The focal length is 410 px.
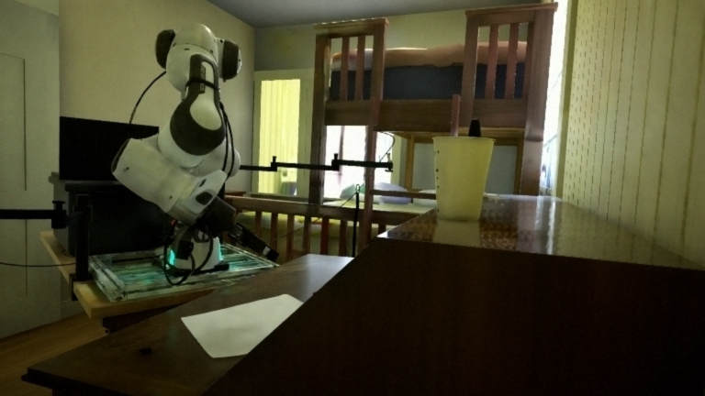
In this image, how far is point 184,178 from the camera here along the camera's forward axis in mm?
768

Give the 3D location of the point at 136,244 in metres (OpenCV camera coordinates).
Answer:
(-0.862, 0.185, 1.622)

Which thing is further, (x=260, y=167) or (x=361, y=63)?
(x=361, y=63)

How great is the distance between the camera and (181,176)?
0.766 metres

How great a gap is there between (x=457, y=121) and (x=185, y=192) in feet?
4.218

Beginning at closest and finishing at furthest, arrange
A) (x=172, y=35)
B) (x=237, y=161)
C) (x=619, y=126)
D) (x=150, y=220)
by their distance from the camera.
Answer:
1. (x=619, y=126)
2. (x=172, y=35)
3. (x=237, y=161)
4. (x=150, y=220)

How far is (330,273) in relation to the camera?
1.238m

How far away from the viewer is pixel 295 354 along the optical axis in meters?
0.435

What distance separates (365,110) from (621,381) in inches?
68.44

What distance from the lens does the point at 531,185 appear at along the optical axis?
1705 mm

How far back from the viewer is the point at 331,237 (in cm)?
210.7

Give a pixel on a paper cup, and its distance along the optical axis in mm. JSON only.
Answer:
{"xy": [458, 189], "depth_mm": 549}

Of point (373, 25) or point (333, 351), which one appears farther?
point (373, 25)

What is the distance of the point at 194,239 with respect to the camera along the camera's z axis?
1234mm

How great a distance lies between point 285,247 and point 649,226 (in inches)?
73.46

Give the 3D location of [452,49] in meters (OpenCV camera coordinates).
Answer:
(0.454, -0.676, 1.855)

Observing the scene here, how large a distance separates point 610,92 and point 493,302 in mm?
627

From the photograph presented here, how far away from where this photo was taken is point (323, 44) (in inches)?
79.85
